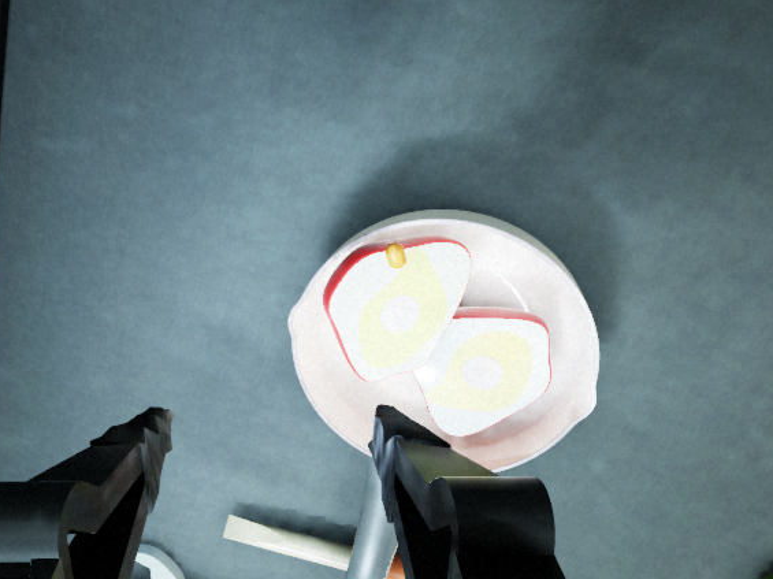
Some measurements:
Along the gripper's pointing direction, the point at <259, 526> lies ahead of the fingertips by 0.112 m.
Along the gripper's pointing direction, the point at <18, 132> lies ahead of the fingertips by 0.134 m.
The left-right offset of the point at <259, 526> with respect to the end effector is 0.011 m left.
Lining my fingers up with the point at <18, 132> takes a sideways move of 0.117 m left.
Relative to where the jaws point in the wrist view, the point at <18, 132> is 0.073 m up.
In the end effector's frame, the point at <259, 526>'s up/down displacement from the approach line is 0.124 m down.
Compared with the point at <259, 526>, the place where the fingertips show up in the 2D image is higher.
